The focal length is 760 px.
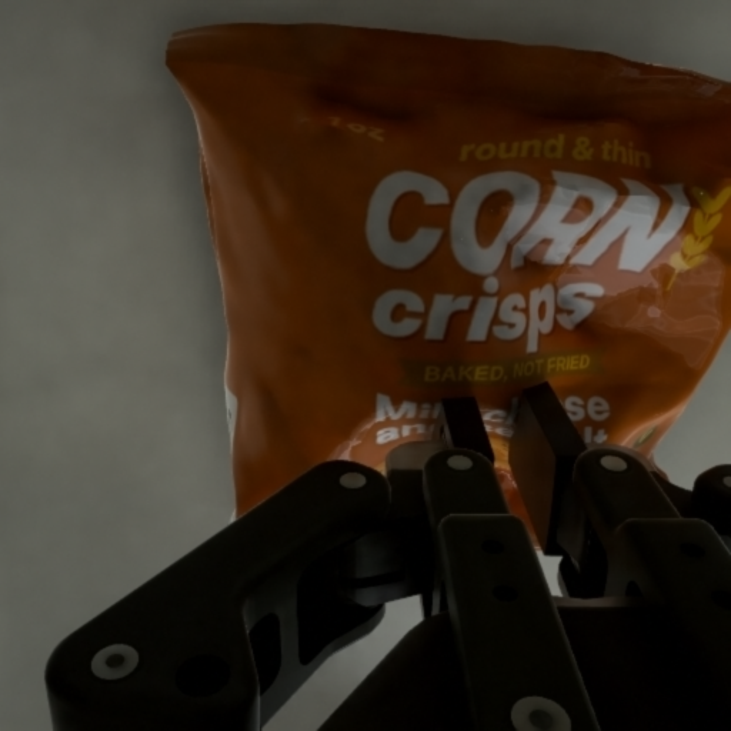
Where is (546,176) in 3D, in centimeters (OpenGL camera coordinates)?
(3.5, 3.7, -14.8)

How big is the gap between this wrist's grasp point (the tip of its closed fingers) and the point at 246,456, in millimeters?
57

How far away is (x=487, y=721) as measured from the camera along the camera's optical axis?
7.2cm

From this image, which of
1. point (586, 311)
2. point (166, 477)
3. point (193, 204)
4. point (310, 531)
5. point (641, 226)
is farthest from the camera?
point (166, 477)

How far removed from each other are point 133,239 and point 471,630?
0.531 ft

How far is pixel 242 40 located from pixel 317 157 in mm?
33

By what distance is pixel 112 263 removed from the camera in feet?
0.701

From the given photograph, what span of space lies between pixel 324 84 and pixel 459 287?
53 mm

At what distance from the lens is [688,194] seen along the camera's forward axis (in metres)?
0.157

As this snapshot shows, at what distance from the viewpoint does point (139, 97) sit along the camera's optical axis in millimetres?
198

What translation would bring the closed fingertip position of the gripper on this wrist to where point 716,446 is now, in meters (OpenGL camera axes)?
(0.083, -0.014, -0.067)

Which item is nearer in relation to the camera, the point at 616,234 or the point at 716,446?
the point at 616,234

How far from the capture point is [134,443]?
0.234 meters

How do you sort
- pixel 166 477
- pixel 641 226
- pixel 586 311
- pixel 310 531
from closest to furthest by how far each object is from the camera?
pixel 310 531, pixel 641 226, pixel 586 311, pixel 166 477

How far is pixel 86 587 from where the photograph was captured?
0.253 metres

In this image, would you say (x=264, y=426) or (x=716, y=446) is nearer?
(x=264, y=426)

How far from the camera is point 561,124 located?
0.161 meters

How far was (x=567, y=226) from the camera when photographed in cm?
15.4

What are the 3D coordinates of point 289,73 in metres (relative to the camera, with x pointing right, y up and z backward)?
(-0.016, 0.062, -0.161)

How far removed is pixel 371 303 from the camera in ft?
0.506

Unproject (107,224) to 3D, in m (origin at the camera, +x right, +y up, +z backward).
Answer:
(-0.071, 0.039, -0.210)

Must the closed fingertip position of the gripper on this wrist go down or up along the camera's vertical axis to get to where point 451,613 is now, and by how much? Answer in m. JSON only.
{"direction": "down", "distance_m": 0.018}

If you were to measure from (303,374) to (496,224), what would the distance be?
0.051 meters

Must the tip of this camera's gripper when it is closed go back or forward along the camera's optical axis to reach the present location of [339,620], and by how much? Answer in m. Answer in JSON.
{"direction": "back", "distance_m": 0.049}

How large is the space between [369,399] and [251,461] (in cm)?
3.7
